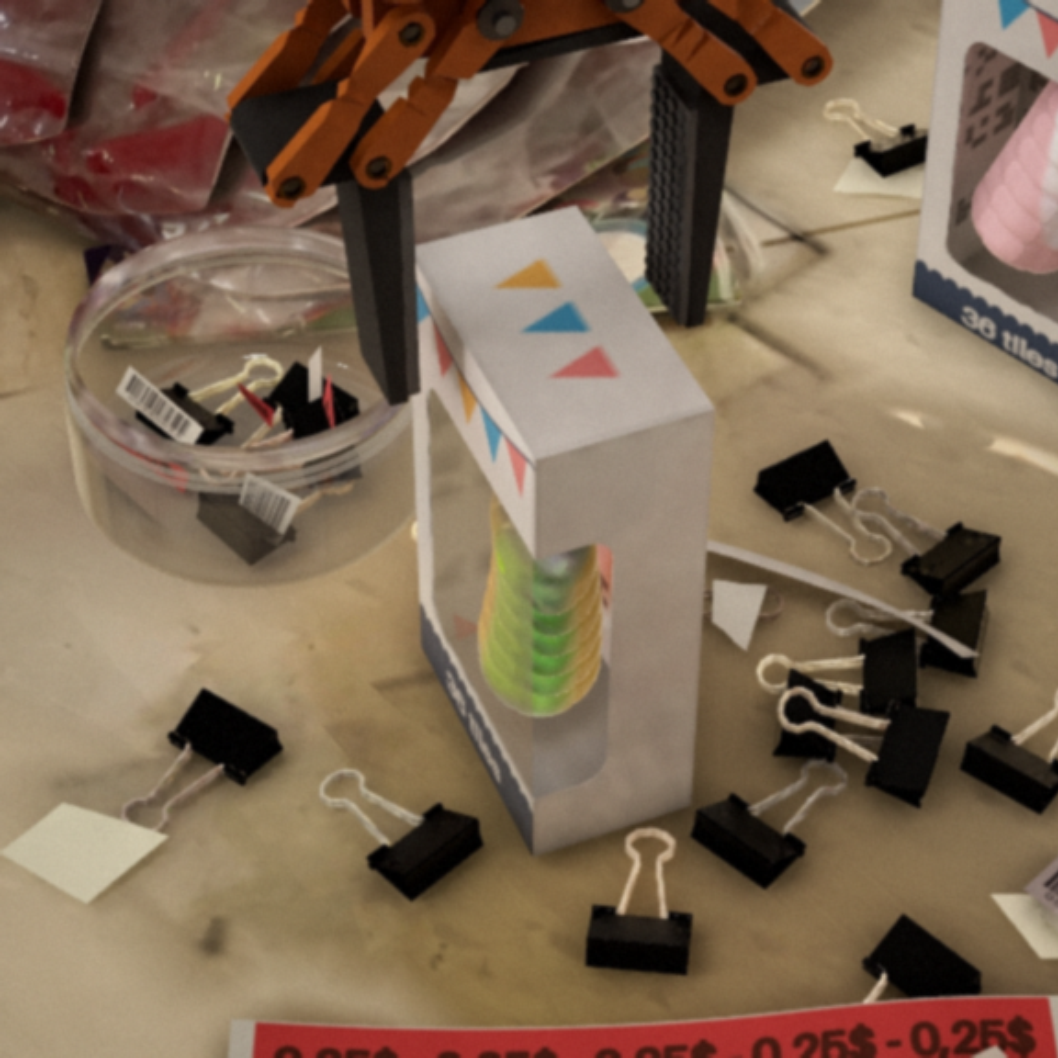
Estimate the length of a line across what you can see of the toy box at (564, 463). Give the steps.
True size ≈ 16.0 cm
Edge pixels: (555, 209), (579, 840)
Apparent size = sqrt((579 - 555)^2 + (840 - 209)^2) = 631 px
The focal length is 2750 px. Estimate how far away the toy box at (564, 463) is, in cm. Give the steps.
Distance = focal length * true size / apparent size = 2750 * 16.0 / 631 = 69.7 cm
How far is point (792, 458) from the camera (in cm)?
79.5
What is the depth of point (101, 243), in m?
0.87
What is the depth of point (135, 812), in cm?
70.2
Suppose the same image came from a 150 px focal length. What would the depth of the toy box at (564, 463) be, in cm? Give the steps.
Distance = focal length * true size / apparent size = 150 * 16.0 / 631 = 3.8 cm
